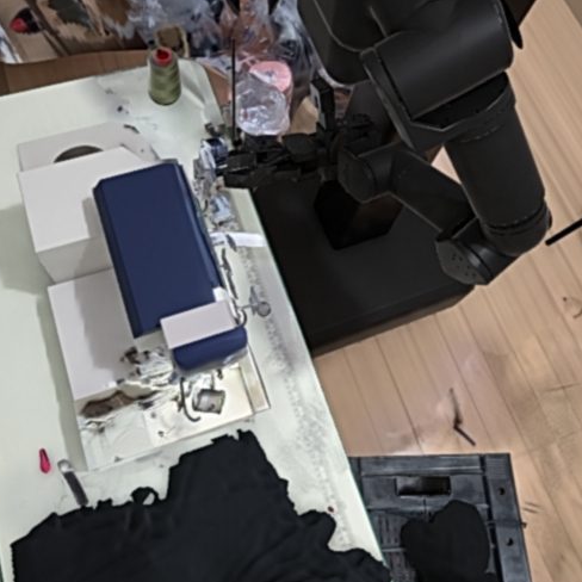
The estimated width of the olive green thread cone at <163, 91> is 6 cm.
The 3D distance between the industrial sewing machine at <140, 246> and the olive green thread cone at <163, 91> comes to 51 cm.
